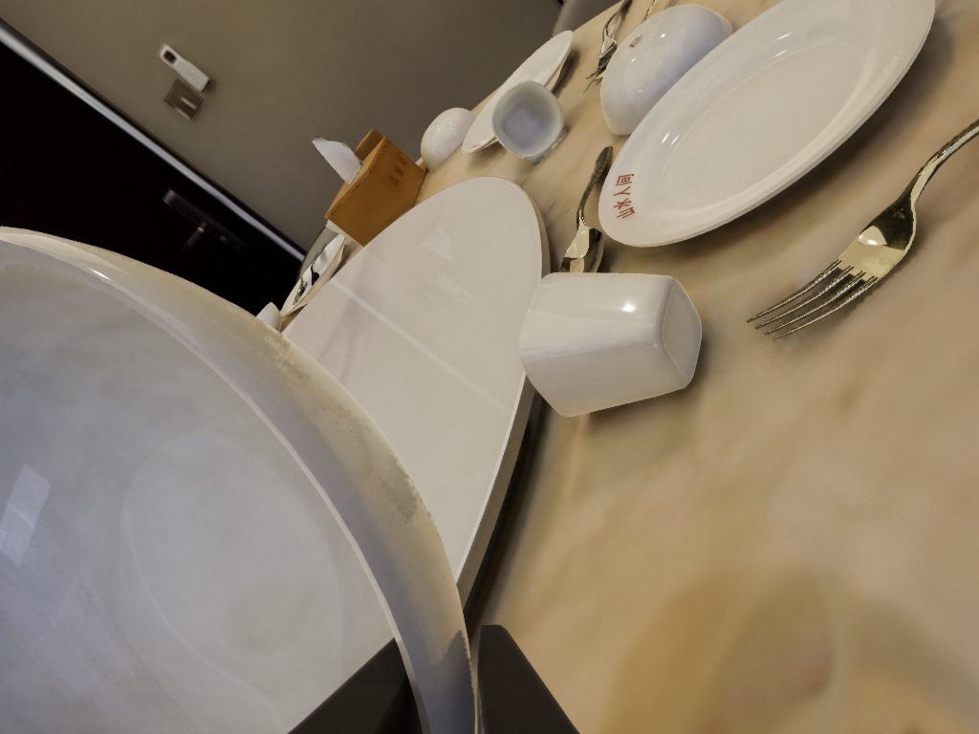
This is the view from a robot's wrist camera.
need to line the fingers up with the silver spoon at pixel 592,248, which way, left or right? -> right
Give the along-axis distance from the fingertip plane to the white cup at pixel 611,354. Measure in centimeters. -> about 20.3 centimeters
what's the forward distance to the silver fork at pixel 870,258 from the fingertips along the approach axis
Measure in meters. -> about 0.190 meters
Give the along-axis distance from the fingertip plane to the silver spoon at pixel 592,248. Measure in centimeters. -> about 38.0 centimeters
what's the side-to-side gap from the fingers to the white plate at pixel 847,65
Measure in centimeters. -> right: 19.7 centimeters
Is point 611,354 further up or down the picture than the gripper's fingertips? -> up
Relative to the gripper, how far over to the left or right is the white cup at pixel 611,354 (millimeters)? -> right: 58 millimeters
